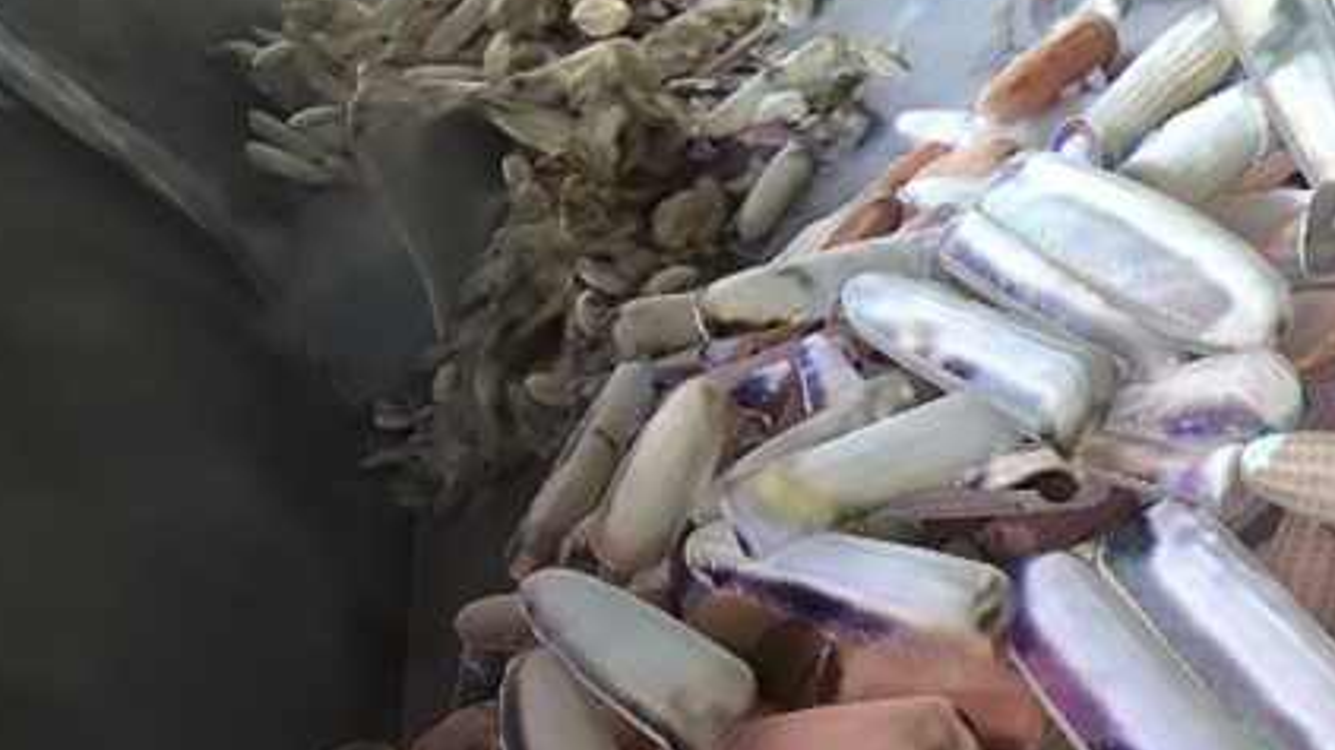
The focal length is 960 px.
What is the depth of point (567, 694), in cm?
37.7
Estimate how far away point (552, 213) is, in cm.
90.9
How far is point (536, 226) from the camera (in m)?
0.858
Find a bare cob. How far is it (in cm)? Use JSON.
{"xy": [1244, 295], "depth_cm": 33.6}
